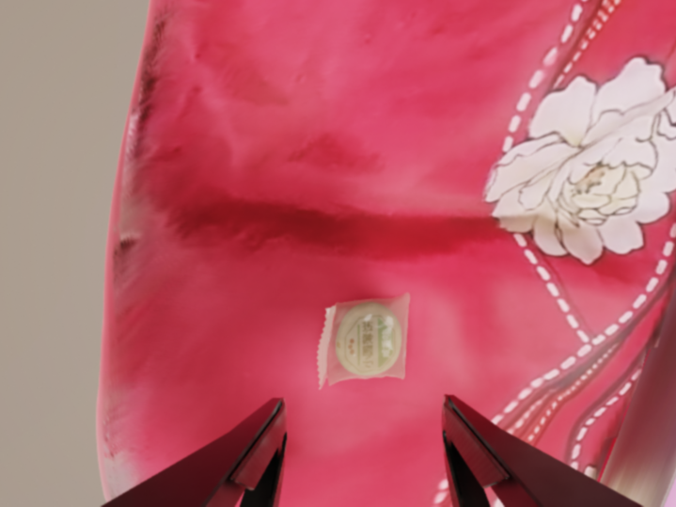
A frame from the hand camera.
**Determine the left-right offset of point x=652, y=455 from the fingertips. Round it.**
Right by 14cm.

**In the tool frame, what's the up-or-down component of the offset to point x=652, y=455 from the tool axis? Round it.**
Down by 6cm.

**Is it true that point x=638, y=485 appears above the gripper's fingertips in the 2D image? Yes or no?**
No.

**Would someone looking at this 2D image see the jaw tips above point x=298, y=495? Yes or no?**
Yes.

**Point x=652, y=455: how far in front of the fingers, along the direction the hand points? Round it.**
5cm.

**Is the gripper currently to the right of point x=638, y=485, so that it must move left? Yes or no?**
No.

